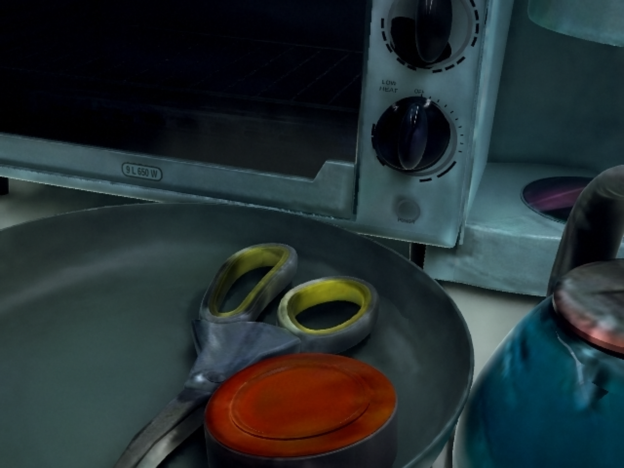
The depth of the surface at [28, 170] is 49.2 cm.
The z-distance from the camera to the surface at [394, 342] is 39.1 cm.
The straight-line distance between the scissors seen at [178, 419] and the surface at [361, 384] is 7.1 cm.
Seen from the camera, the scissors seen at [178, 419] lies at a depth of 32.1 cm.
Comparing the surface at [92, 445] and the surface at [487, 344], the smaller distance from the camera belongs to the surface at [92, 445].
From where the picture was taken, the surface at [361, 384] is about 32.3 cm away.
